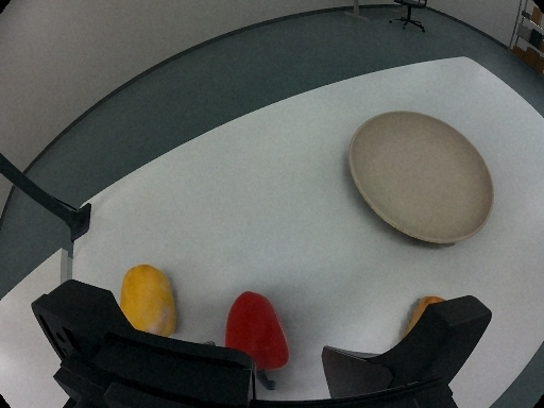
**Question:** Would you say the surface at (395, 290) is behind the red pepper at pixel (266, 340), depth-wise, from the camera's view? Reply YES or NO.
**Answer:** YES

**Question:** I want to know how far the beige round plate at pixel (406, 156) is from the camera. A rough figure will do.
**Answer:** 0.29m

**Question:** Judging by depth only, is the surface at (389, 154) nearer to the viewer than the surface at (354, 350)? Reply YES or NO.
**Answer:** NO

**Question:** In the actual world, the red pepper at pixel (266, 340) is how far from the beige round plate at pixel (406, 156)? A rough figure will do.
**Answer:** 0.30m

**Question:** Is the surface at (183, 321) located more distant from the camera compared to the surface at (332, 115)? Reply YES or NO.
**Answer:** NO

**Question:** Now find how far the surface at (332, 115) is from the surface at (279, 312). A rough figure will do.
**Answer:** 0.32m

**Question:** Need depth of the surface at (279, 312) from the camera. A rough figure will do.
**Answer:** 0.23m

